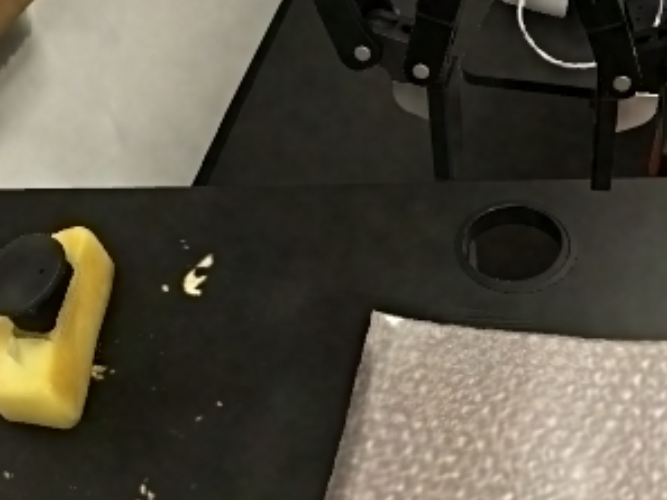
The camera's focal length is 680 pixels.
- the spot at pixel (407, 492) observed depth: 36.4 centimeters
- closest to lens, the spot at pixel (149, 252) or the spot at pixel (434, 104): The spot at pixel (434, 104)
- depth to the spot at pixel (212, 397): 43.9 centimeters
- the spot at pixel (209, 61) z distance from camera: 174.0 centimeters
- depth at the spot at pixel (311, 128): 180.5 centimeters
